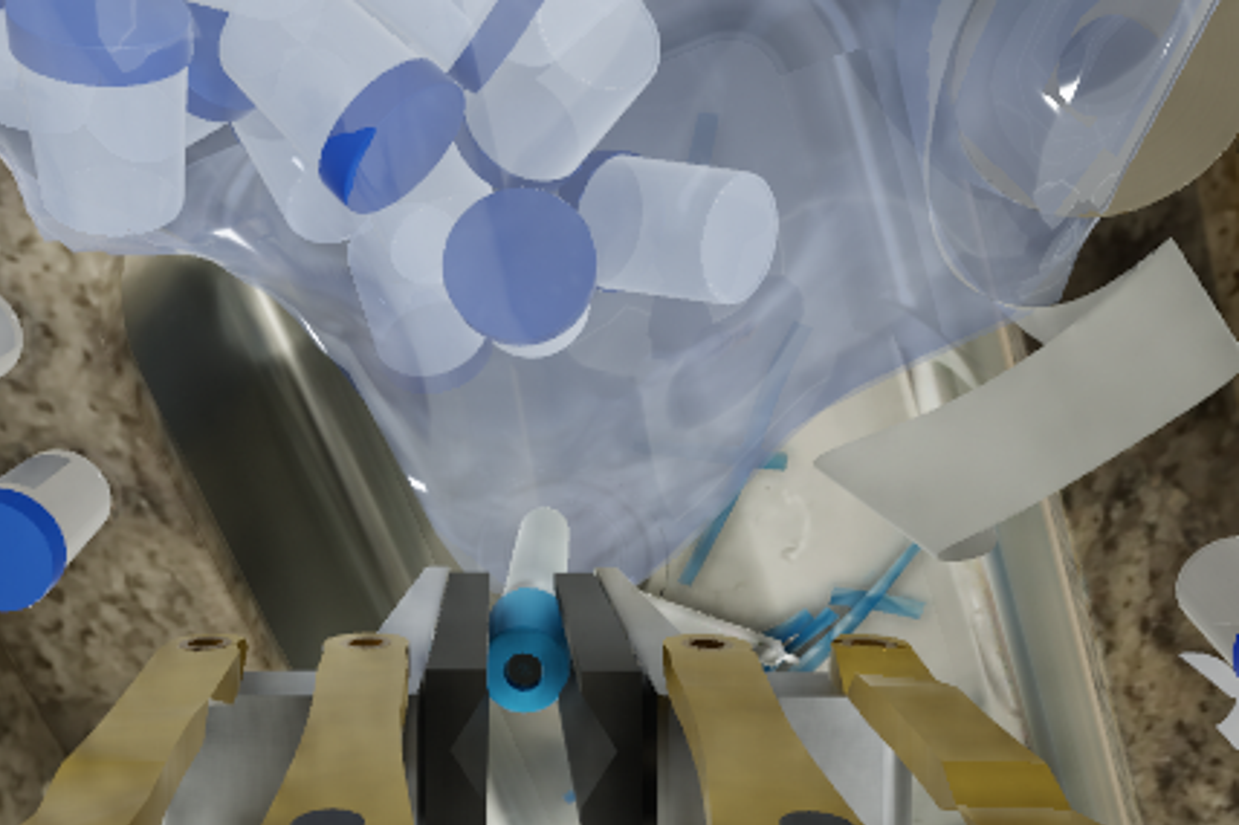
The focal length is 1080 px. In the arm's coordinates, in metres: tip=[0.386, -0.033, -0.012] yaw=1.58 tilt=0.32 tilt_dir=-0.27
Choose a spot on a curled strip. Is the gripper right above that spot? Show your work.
Curled strip: at (1147, 351)
Spot straight below the gripper: (531, 555)
Offset right in the image ≈ 0.191 m
Offset up in the image ≈ 0.005 m
Image right, in the arm's axes = (cos(yaw), sin(yaw)) = (cos(1.58), sin(1.58)) = (-0.009, 1.000)
Image up, in the arm's axes = (-sin(yaw), cos(yaw)) = (-1.000, -0.009)
Move = offset right × image right + offset up × image up = 0.191 × (-0.009, 1.000) + 0.005 × (-1.000, -0.009) = (-0.007, 0.191) m
Goal = tip + move = (0.386, -0.033) + (-0.007, 0.191) = (0.379, 0.158) m
Length of the move = √((-0.007)² + 0.191²) = 0.191 m
Lined up (within 0.02 m)? 0.191 ≥ 0.02, so no
